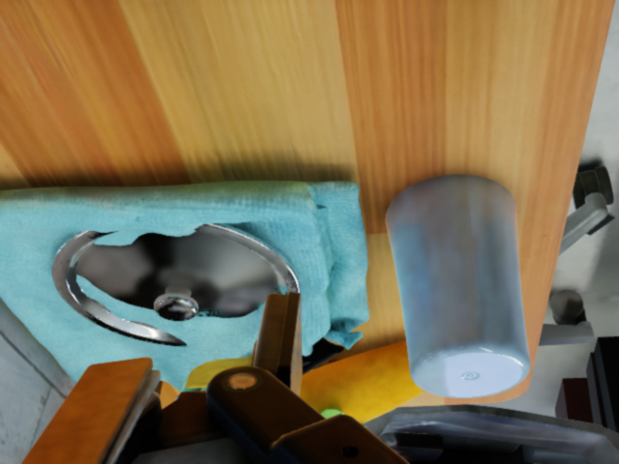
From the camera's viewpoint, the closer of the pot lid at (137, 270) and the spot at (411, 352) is the spot at (411, 352).
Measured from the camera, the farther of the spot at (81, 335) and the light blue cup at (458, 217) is the spot at (81, 335).
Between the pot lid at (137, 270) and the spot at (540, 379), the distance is 1.59 m.
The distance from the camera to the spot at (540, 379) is 1.72 m.
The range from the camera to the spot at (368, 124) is 0.24 m.
